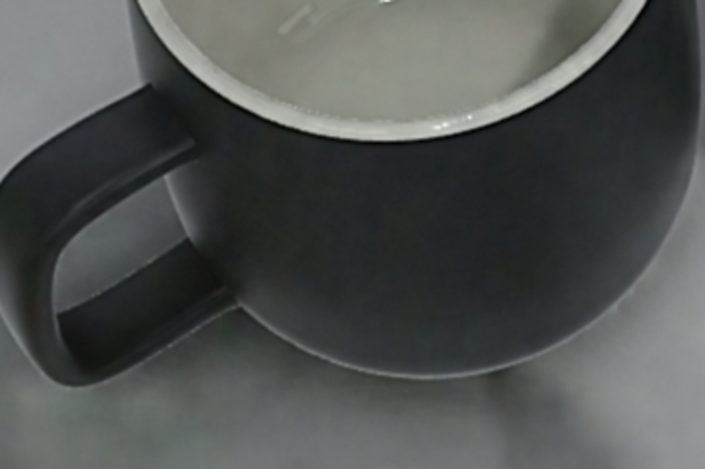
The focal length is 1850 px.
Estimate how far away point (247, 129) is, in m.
0.254
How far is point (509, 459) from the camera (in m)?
0.325
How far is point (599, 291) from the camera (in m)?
0.302
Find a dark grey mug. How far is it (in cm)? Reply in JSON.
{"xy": [411, 87], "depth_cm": 34.5}
